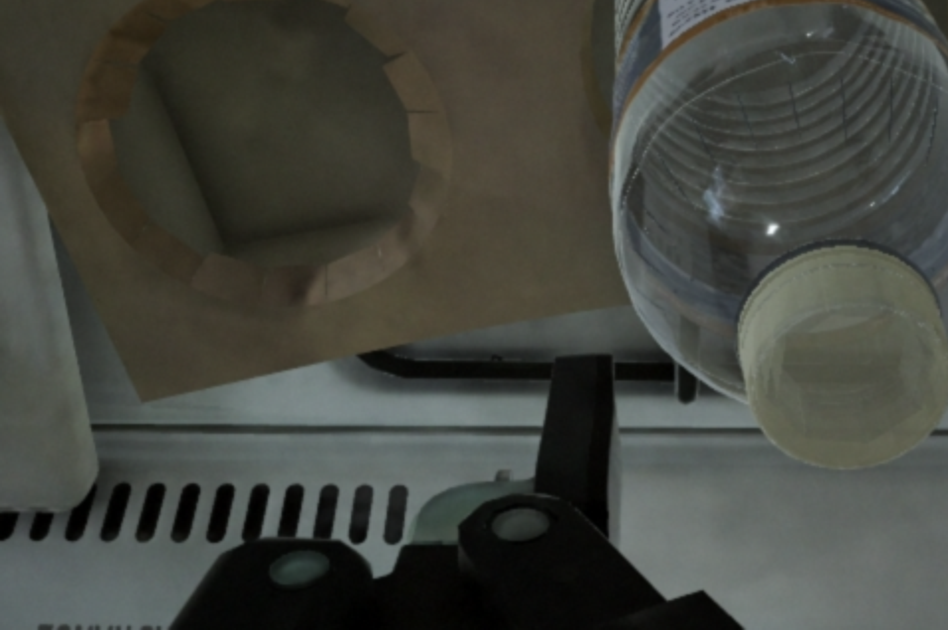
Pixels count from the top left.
[request] Looking at this frame, should the TCP go left to align with the spot at <143, 450>?
a. No b. Yes
[reply] b. Yes
[request] What's the approach distance from the fingertips to the water bottle at <816, 70>?
a. 0.012 meters b. 0.007 meters c. 0.035 meters d. 0.021 meters
[reply] c. 0.035 meters
[request] Still short of the spot at <143, 450> after the jaws advance 0.6 meters straight ahead?
a. No b. Yes
[reply] a. No
